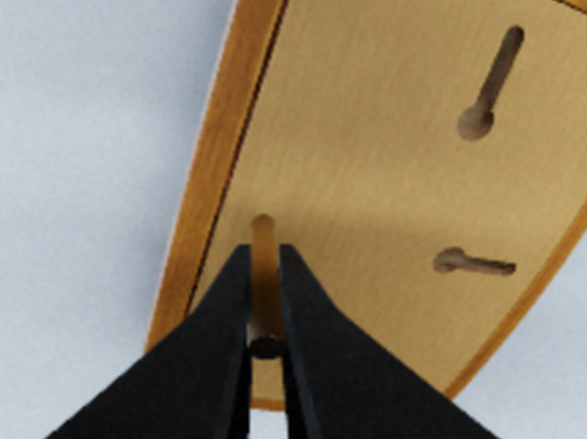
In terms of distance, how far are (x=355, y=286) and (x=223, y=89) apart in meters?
0.070

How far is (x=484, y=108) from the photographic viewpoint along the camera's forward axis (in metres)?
0.123

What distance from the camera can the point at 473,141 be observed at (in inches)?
4.80

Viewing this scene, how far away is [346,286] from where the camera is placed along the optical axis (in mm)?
148

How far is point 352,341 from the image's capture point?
0.234 feet

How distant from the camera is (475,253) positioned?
0.146 meters

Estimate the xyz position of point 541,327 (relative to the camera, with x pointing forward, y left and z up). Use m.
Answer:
(0.219, -0.113, -0.053)

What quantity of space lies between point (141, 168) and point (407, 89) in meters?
0.085

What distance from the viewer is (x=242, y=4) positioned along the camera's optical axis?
0.097 metres

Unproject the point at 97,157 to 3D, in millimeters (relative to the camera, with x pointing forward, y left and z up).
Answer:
(151, 60, 18)

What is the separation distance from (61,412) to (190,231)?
0.169 metres

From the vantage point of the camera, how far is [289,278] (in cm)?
9.4

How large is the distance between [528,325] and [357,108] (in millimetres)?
156

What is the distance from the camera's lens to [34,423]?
9.63 inches

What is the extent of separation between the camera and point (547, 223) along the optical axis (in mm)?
142

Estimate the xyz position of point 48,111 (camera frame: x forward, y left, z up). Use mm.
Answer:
(140, 73, 30)

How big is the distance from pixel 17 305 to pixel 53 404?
7.3cm

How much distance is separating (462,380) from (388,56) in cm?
13.5
